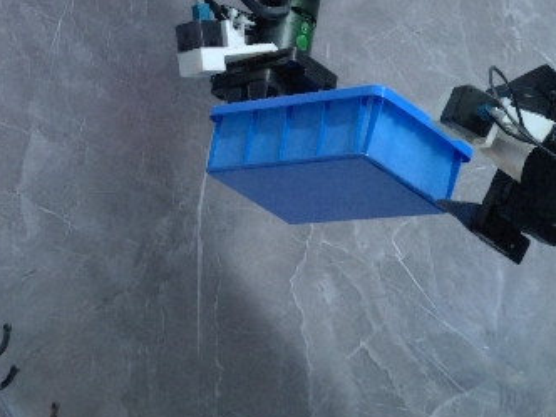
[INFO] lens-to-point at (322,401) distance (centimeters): 175
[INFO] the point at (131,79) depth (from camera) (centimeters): 196
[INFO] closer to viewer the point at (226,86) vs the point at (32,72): point at (226,86)
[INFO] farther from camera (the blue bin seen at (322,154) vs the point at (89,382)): point at (89,382)
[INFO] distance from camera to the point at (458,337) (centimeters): 176
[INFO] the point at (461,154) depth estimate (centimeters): 159
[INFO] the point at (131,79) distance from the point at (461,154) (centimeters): 49
